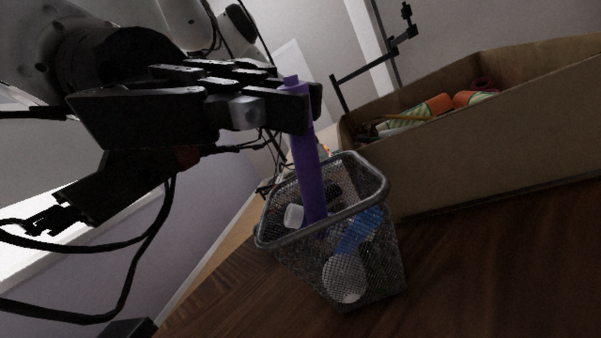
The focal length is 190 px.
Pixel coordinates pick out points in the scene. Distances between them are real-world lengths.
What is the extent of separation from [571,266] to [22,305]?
0.326 m

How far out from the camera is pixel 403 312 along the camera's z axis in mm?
154

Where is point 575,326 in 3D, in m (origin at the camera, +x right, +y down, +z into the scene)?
(0.156, 0.089, 0.110)

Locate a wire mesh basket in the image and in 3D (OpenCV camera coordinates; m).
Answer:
(384, 179), at (0.052, 0.007, 0.121)

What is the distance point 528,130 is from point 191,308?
0.429 meters

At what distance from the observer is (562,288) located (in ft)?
0.408

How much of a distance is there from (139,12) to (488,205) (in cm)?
42.1

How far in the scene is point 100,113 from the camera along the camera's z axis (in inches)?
3.46

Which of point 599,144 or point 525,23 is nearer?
point 599,144

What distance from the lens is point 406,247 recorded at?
199 mm

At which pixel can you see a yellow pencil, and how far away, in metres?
[430,117], 0.264 metres

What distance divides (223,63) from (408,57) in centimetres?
158.3

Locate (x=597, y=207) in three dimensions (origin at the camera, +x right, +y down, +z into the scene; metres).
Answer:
(0.231, 0.030, 0.151)

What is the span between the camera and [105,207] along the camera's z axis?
163 mm

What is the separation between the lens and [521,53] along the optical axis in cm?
23.0

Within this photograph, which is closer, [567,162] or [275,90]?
[275,90]

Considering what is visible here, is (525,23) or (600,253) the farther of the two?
(525,23)

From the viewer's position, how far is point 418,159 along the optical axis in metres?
0.189

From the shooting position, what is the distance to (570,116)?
15.3 cm
